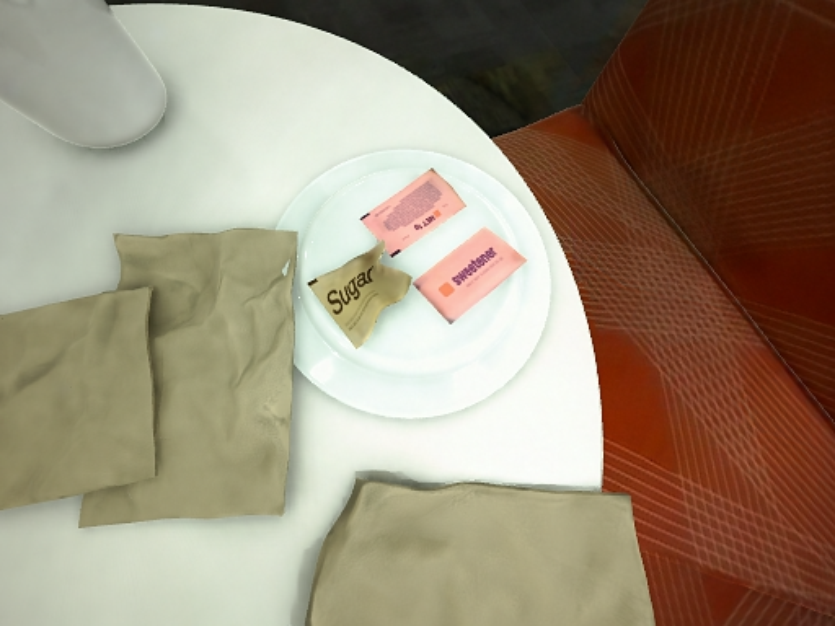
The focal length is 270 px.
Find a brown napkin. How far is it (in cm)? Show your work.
Position in the image: (225, 379)
Edges: (182, 518), (196, 233)
Size in the image = √((196 - 182)² + (518 - 233)²) = 285 px
Physical size ≈ 16.2 cm
Distance from the camera = focal length · physical size / size in the image = 270 · 16.2 / 285 = 15.3 cm
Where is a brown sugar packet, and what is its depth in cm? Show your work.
Position in the image: (346, 300)
Edges: (331, 317), (393, 269)
Size in the image = √((393 - 331)² + (317 - 269)²) = 78 px
Physical size ≈ 4.5 cm
Distance from the camera = focal length · physical size / size in the image = 270 · 4.5 / 78 = 15.6 cm
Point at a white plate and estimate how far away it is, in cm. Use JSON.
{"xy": [411, 352], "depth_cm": 15.2}
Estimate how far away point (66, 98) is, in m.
0.15
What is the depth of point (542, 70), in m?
1.30
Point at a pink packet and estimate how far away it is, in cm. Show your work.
Position in the image: (432, 198)
Edges: (376, 238), (451, 185)
Size in the image = √((451 - 376)² + (238 - 185)²) = 92 px
Physical size ≈ 6.2 cm
Distance from the camera = focal length · physical size / size in the image = 270 · 6.2 / 92 = 18.2 cm
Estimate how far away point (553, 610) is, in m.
0.13
